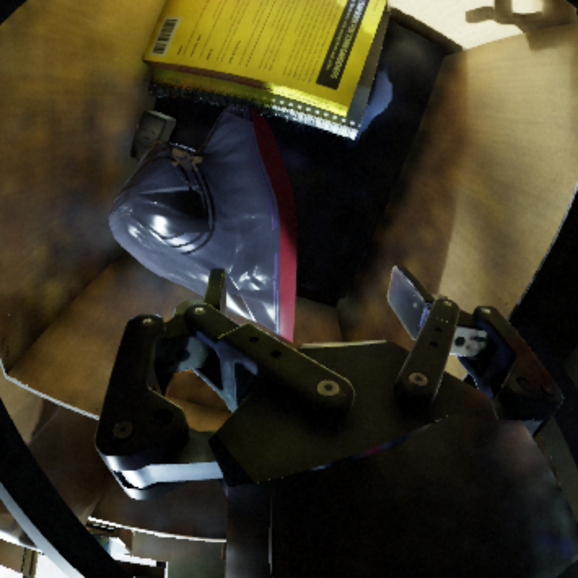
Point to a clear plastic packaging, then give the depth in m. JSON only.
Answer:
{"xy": [248, 189], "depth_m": 0.284}

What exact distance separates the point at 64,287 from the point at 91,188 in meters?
0.098

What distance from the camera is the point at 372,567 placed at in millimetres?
27

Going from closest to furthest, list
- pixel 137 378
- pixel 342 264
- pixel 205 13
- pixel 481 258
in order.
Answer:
1. pixel 137 378
2. pixel 481 258
3. pixel 205 13
4. pixel 342 264

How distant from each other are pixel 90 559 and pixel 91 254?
0.326 m

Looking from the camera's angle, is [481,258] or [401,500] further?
[481,258]

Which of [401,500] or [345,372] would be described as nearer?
[401,500]

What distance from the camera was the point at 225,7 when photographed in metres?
0.213

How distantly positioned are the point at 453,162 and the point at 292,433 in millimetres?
273

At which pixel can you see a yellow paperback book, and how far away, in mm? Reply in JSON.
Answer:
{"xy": [275, 46], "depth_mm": 225}

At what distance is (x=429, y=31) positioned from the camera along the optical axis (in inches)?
9.42

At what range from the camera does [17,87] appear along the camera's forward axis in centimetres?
10.6

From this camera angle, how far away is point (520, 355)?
0.302 feet

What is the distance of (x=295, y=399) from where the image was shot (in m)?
0.075

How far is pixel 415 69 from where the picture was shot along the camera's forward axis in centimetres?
25.3

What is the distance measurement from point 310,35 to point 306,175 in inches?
5.93

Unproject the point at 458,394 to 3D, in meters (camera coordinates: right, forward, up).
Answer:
(0.050, 0.081, -0.030)

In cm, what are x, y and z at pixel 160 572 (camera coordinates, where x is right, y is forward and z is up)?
(-63.3, 109.7, -149.8)

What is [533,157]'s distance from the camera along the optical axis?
15.1 centimetres
